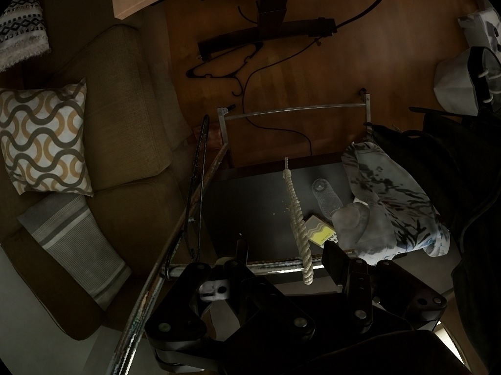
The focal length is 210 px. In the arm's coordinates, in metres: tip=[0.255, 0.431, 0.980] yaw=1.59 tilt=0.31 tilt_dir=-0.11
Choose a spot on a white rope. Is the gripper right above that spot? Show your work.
White rope: at (300, 238)
Going straight down, the gripper lands at: (264, 115)
Error right in the picture ≈ 0.039 m
Error up in the picture ≈ -0.062 m
Picture right, in the arm's axes = (cos(yaw), sin(yaw)) = (cos(1.59), sin(1.59)) = (-0.019, 1.000)
Picture up, in the arm's axes = (-sin(yaw), cos(yaw)) = (-1.000, -0.019)
Move = error right × picture right + error up × picture up = 0.039 × (-0.019, 1.000) + (-0.062) × (-1.000, -0.019) = (0.061, 0.040) m
Target = tip + move = (0.255, 0.431) + (0.061, 0.040) = (0.316, 0.471) m
Length of the move = √(0.061² + 0.040²) = 0.073 m
Lined up (within 0.02 m)? 0.073 ≥ 0.02, so no
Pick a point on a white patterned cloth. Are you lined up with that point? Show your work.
White patterned cloth: at (383, 225)
Going straight down, the gripper lands at: (264, 115)
Error right in the picture ≈ 0.174 m
Error up in the picture ≈ -0.043 m
Picture right, in the arm's axes = (cos(yaw), sin(yaw)) = (cos(1.59), sin(1.59)) = (-0.019, 1.000)
Picture up, in the arm's axes = (-sin(yaw), cos(yaw)) = (-1.000, -0.019)
Move = error right × picture right + error up × picture up = 0.174 × (-0.019, 1.000) + (-0.043) × (-1.000, -0.019) = (0.040, 0.175) m
Target = tip + move = (0.255, 0.431) + (0.040, 0.175) = (0.295, 0.606) m
Length of the move = √(0.040² + 0.175²) = 0.180 m
Lined up (within 0.02 m)? 0.180 ≥ 0.02, so no
